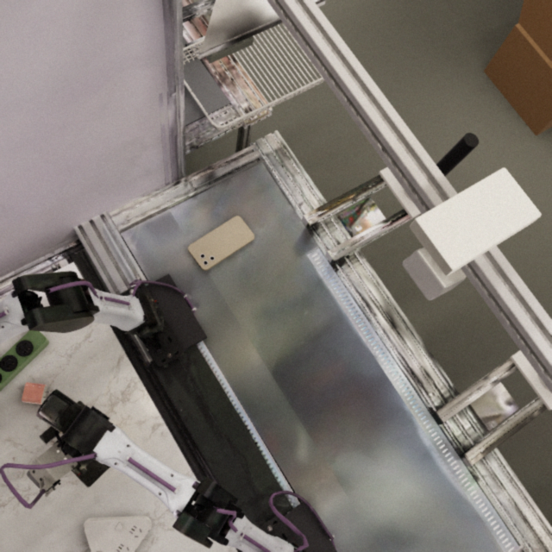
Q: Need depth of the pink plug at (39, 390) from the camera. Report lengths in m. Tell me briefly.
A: The pink plug at (39, 390) sits 1.38 m from the camera.
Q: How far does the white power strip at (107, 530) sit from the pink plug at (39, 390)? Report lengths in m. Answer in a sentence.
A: The real-world distance between the pink plug at (39, 390) and the white power strip at (107, 530) is approximately 0.34 m.
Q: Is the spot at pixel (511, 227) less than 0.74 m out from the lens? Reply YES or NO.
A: YES.
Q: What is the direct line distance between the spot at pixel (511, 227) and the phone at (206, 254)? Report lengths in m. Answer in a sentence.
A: The vector from the spot at pixel (511, 227) to the phone at (206, 254) has a length of 1.07 m.
